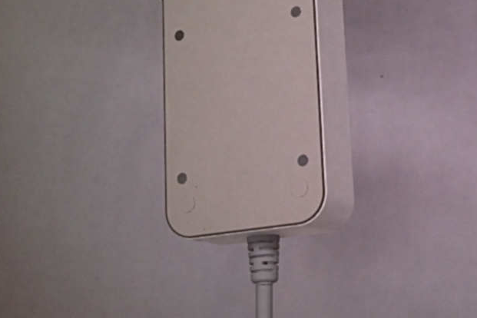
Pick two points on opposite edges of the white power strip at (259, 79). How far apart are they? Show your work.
True span ≈ 7.3 cm
Opposite edges: (163, 81), (347, 78)
Span in the image = √((347 - 163)² + (81 - 78)²) = 184 px
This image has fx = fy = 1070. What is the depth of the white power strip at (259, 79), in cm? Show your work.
Depth = focal length × true span / span in the image = 1070 × 7.3 / 184 = 42.5 cm
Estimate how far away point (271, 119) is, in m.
0.404
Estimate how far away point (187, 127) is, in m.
0.417
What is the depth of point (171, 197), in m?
0.413
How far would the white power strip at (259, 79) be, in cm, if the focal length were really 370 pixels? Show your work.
Depth = focal length × true span / span in the image = 370 × 7.3 / 184 = 14.7 cm
